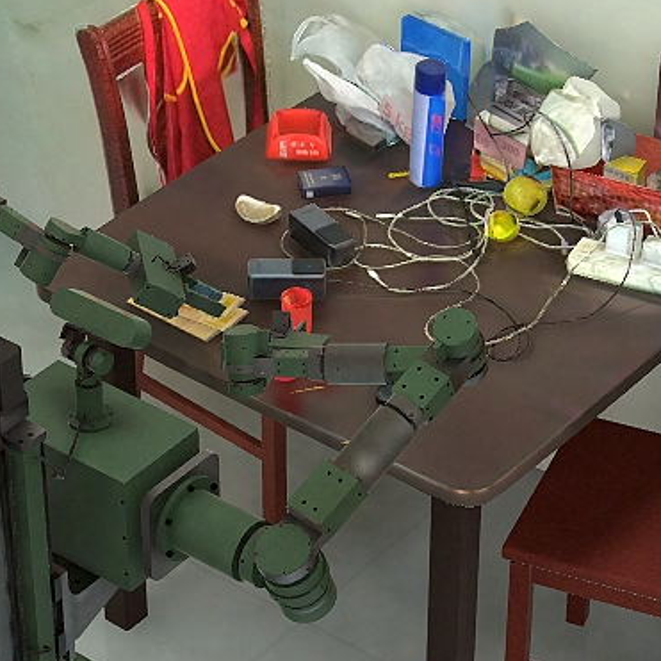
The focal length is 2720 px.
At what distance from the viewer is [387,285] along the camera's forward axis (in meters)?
4.499

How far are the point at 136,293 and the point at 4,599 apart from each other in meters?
0.592

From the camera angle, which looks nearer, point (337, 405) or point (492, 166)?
point (337, 405)

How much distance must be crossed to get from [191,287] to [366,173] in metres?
0.610

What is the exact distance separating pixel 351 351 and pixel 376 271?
668 millimetres

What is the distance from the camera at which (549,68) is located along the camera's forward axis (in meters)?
4.679

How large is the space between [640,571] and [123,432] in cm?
98.7

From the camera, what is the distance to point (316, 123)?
16.063ft

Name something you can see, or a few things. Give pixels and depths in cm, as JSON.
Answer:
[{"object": "red plastic container", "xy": [312, 129], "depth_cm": 490.1}, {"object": "dark grey power bank", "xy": [326, 230], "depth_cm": 455.1}]

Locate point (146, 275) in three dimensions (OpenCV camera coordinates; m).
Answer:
(-0.282, -0.085, 4.173)

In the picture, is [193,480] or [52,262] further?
[52,262]

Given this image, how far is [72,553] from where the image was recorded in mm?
3934

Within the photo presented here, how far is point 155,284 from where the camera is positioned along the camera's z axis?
4.168 metres

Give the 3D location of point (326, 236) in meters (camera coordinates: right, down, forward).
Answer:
(-0.006, -0.158, 4.538)

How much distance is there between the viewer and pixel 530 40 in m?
4.714

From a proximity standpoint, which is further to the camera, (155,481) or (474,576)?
(474,576)

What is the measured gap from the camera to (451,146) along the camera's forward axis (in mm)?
4866

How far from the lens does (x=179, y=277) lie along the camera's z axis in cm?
423.7
